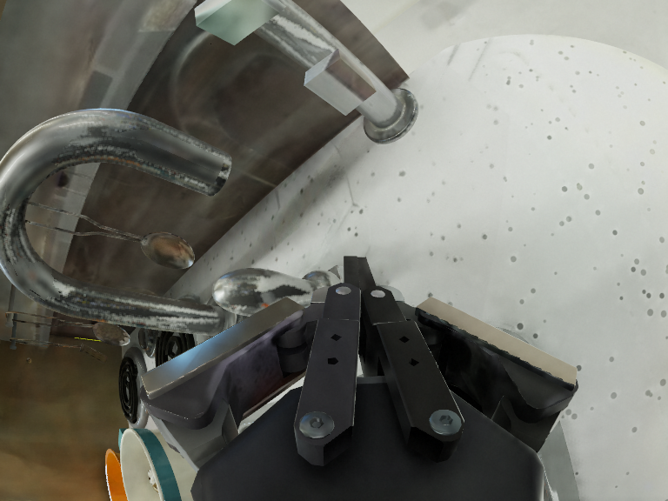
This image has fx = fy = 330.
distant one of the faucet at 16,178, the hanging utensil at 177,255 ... The hanging utensil.
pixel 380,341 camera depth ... 8.3 centimeters.
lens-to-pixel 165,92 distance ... 17.1 centimeters.
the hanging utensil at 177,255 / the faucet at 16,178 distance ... 16.1 centimeters.
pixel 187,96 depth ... 17.9 centimeters.
